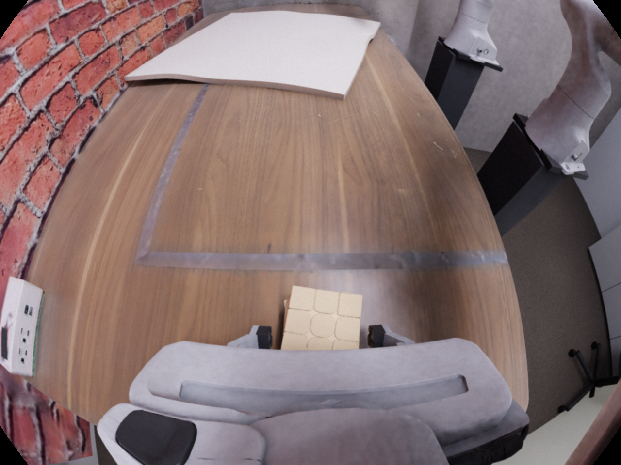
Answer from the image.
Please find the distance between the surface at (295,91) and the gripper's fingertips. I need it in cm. 40.2
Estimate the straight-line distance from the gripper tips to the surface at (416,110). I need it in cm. 40.7
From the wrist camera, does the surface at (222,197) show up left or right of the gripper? left
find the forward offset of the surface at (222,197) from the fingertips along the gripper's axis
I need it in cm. 11.9
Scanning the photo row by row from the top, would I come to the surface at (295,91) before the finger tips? yes
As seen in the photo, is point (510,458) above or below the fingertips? below
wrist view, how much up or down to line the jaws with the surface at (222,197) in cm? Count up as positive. 11.1
